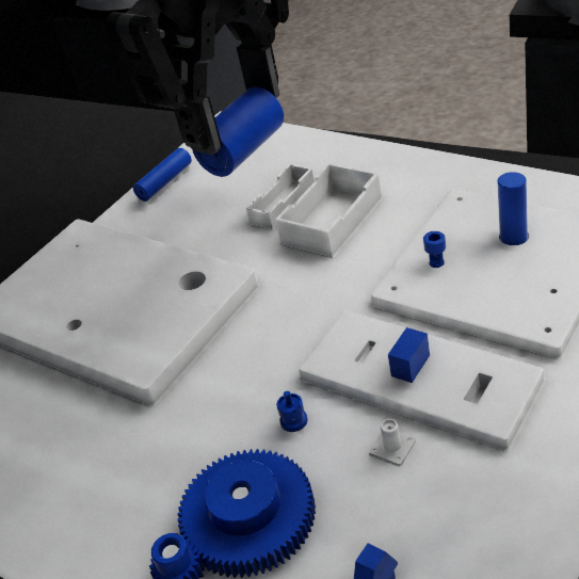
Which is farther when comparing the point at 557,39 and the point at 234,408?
the point at 557,39

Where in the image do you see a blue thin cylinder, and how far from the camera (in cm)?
(154,185), 64.5 cm

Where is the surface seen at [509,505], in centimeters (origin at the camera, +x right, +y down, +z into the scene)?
(9.8, 9.6, 41.2)

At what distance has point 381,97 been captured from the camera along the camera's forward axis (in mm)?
2317

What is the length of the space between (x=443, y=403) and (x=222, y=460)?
0.364ft

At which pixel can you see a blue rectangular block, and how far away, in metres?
(404, 351), 0.460 metres

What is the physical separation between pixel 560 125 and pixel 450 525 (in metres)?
0.47

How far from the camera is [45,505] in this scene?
45.9 centimetres

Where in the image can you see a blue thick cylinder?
(262,116)

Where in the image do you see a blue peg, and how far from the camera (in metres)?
(508, 195), 0.509 metres

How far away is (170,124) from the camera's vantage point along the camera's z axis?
0.74m

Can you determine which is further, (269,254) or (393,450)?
(269,254)

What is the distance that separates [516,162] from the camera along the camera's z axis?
0.62 metres

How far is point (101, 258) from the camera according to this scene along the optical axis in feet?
1.92

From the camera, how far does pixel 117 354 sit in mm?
513

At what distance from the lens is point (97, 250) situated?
592 mm

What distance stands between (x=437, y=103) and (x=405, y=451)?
1.91 meters

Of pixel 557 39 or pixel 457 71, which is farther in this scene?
pixel 457 71

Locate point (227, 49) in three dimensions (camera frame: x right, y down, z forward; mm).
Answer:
(-69, -268, 1014)

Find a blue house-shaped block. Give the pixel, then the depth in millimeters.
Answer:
(381,573), 377 millimeters

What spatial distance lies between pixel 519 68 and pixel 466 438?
2030mm

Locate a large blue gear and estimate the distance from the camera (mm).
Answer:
(255, 531), 413 mm

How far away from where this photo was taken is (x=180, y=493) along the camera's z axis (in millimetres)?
450
